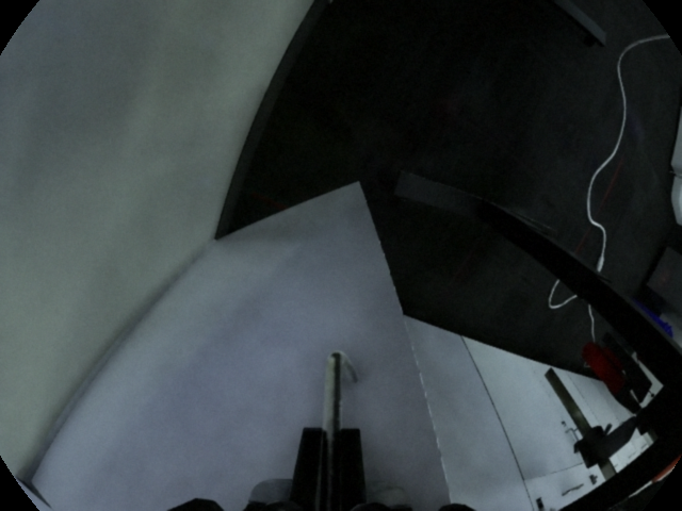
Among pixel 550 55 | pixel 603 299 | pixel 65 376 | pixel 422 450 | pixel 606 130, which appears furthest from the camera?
pixel 606 130

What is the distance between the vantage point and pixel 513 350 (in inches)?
41.68

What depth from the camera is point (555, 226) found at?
2.615ft

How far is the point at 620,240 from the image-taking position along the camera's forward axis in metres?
0.811

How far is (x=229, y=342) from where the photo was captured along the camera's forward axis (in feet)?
0.728

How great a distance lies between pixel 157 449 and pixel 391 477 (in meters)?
0.160

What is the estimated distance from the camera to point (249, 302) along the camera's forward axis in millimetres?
278

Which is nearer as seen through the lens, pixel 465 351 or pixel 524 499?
pixel 524 499

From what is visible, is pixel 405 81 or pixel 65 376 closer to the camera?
pixel 65 376

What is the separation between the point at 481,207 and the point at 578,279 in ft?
1.310

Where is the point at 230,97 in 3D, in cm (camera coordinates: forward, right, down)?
(40.2, -19.7, -28.2)

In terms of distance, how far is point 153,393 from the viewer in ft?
0.605

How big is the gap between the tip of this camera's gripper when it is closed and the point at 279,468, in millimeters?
43

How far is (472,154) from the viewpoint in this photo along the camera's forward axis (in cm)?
71.0

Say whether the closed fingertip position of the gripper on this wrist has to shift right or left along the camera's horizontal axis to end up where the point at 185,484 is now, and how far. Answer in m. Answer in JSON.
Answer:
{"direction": "left", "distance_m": 0.085}

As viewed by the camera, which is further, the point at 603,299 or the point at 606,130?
the point at 606,130

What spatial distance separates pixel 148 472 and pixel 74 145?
258 mm

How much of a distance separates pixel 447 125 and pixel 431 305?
0.609 m

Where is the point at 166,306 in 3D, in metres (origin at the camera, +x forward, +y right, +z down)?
(0.383, -0.289, 0.084)

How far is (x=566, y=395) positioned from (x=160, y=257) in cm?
65.5

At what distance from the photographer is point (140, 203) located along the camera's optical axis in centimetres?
28.9

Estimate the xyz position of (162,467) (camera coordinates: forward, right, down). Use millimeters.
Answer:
(110, -114, 136)

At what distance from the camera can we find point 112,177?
211 millimetres

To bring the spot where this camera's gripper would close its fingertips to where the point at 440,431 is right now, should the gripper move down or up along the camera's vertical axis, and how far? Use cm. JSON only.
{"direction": "down", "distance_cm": 29.0}

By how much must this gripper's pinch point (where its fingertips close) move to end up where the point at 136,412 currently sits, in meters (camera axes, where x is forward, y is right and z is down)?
(0.078, -0.177, 0.066)

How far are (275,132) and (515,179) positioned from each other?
2.476 feet

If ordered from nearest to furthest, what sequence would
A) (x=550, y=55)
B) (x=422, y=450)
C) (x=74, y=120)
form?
(x=422, y=450) → (x=74, y=120) → (x=550, y=55)
